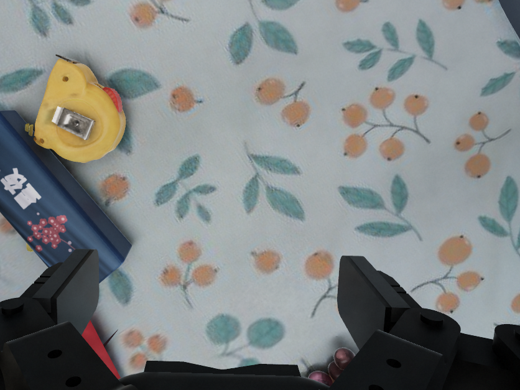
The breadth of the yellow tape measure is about 6.8 cm.
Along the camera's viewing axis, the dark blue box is 31.8 cm out.
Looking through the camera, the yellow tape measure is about 31.7 cm away.
